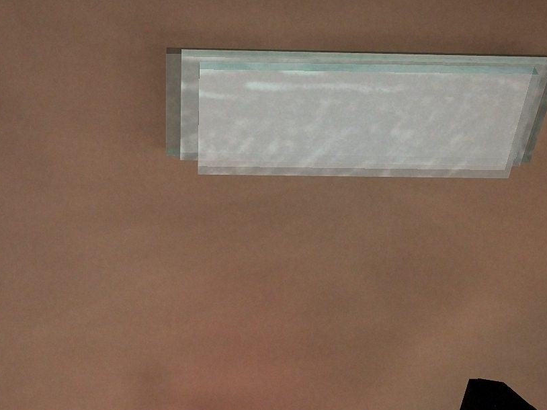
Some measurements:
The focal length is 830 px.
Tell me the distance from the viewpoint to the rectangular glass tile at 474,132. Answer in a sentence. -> In this image, the depth of the rectangular glass tile at 474,132 is roughly 18.2 centimeters.
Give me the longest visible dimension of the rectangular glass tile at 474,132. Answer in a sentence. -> Measured along its longest side, the rectangular glass tile at 474,132 is about 7.1 centimeters.
